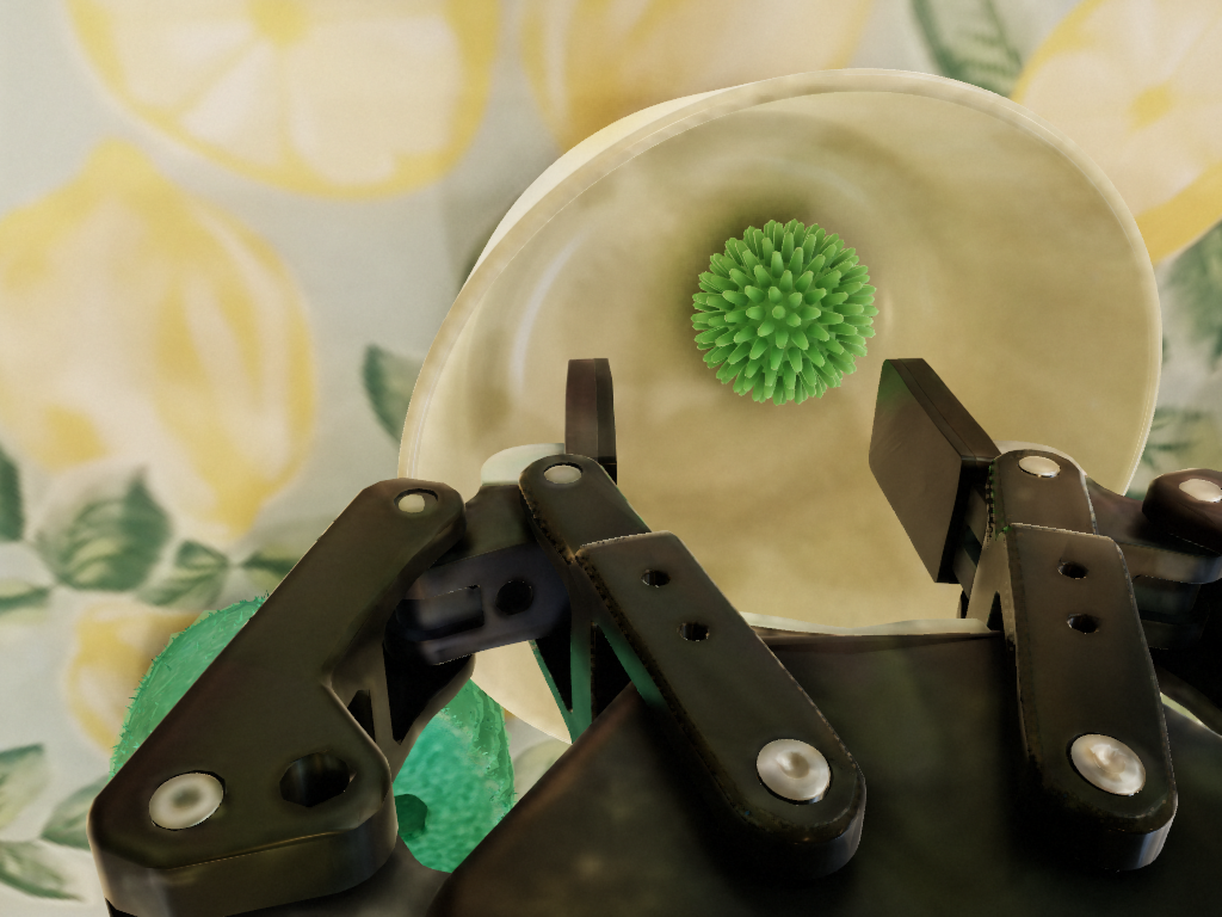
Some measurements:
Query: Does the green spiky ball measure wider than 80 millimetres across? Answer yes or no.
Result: no
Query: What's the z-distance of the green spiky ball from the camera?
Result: ~194 millimetres
